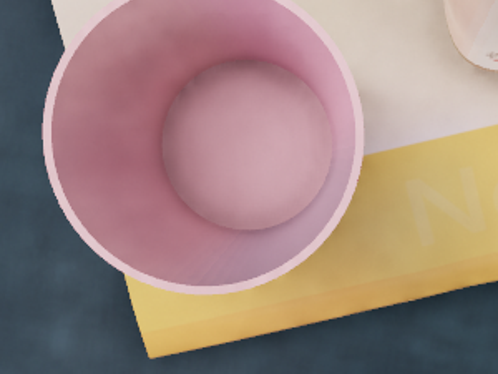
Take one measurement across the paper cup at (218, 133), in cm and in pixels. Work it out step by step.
Physical size ≈ 7.6 cm
Endpoints: (43, 133), (363, 133)
Size in the image = 363 − 43 = 320 px
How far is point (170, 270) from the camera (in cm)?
28.3
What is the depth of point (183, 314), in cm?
37.2
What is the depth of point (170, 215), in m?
0.334
